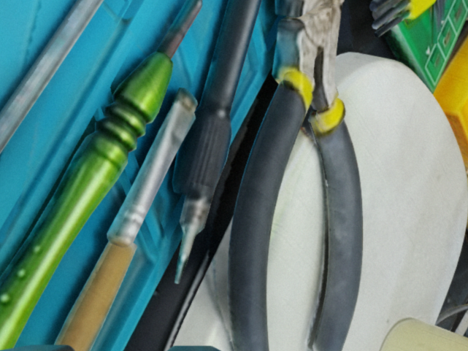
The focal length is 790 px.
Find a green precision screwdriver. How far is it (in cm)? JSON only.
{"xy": [87, 168], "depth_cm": 16.9}
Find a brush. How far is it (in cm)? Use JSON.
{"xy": [136, 209], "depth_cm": 18.6}
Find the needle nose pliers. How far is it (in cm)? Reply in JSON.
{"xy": [312, 67], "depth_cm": 21.5}
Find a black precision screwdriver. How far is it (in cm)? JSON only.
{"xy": [193, 157], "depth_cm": 20.0}
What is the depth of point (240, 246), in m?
0.211
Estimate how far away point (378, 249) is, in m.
0.280
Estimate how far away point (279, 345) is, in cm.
24.4
